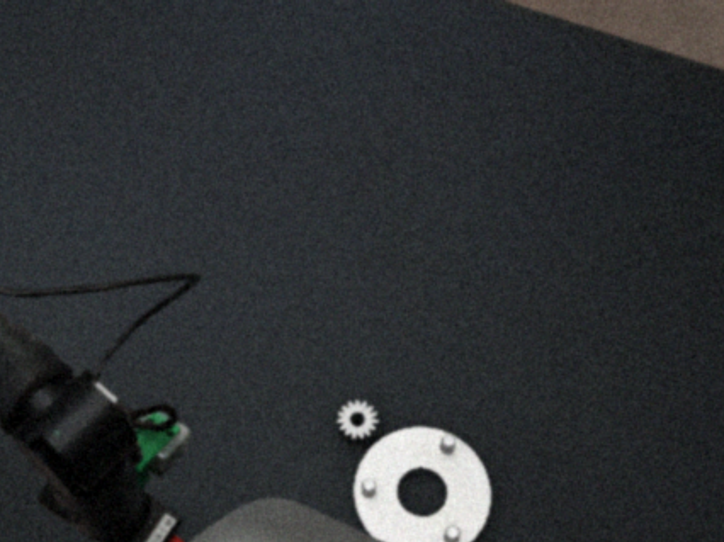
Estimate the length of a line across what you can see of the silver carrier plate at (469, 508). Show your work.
Actual size: about 13.7 cm
Opposite edges: (360, 462), (485, 519)
Size in the image = sqrt((485 - 360)^2 + (519 - 462)^2) = 137 px
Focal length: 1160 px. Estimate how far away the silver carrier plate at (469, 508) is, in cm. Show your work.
Depth = focal length * actual size / size in the image = 1160 * 13.7 / 137 = 116.0 cm
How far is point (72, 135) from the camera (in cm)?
139.1
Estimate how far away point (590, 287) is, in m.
1.26
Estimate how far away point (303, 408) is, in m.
1.23
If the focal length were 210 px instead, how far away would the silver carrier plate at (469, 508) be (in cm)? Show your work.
Depth = focal length * actual size / size in the image = 210 * 13.7 / 137 = 21.0 cm
